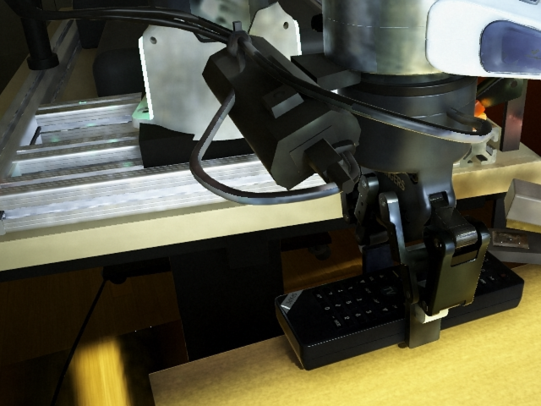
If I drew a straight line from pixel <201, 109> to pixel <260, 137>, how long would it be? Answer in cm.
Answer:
29.1
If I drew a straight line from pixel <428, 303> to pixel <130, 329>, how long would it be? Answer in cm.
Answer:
136.8
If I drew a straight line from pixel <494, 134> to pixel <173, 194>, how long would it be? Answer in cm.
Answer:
30.6
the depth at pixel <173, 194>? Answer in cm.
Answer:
55.4
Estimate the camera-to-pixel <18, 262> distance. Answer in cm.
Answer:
54.5
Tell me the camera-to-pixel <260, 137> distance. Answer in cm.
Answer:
26.4
